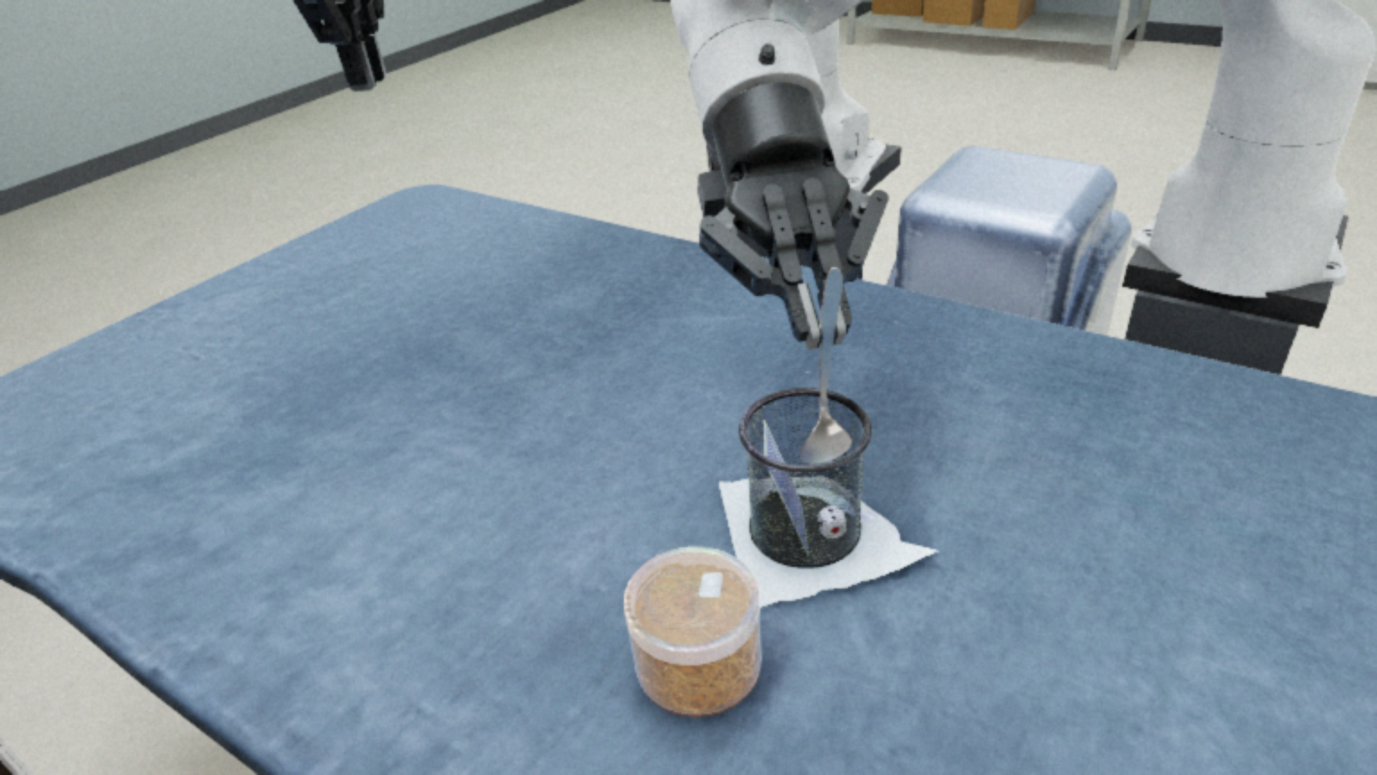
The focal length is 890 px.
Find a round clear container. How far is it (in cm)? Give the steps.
Position in the image: (685, 689)
Edge pixels: (638, 679), (761, 660)
Size in pixels = sqrt((761 - 638)^2 + (679 - 660)^2) = 124 px
Real size ≈ 7.6 cm
Depth = focal length * real size / size in pixels = 890 * 7.6 / 124 = 54.5 cm
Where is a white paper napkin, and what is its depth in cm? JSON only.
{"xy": [874, 549], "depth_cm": 63.0}
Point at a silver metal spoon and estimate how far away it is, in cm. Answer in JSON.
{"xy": [818, 445], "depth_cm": 59.6}
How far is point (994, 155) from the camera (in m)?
1.119
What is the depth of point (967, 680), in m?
0.544
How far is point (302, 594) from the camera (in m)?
0.644
